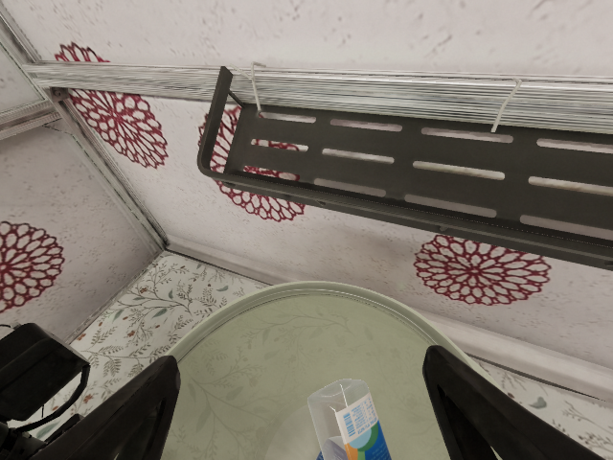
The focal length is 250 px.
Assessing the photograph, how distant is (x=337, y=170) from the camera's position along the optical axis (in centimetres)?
24.9

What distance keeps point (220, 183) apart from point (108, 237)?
0.368 metres

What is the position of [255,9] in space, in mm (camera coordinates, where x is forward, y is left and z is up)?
(253, 49, 220)

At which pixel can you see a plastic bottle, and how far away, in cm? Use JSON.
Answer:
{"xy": [354, 413], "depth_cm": 26.2}

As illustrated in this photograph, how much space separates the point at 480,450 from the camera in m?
0.075

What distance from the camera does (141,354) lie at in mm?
507

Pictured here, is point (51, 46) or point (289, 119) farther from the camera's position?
point (51, 46)

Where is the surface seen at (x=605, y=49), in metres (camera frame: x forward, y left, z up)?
(0.169, -0.217, 0.131)

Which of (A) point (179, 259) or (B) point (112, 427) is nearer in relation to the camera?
(B) point (112, 427)

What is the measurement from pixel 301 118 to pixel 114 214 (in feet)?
1.848

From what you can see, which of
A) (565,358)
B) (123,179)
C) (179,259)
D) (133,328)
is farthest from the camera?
(179,259)

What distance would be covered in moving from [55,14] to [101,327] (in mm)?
545

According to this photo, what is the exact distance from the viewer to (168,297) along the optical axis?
0.593m

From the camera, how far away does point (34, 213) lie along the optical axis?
0.508m

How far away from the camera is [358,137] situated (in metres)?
0.245

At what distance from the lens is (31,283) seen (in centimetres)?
52.9

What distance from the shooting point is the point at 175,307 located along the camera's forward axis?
572 millimetres

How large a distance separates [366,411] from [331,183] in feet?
0.926
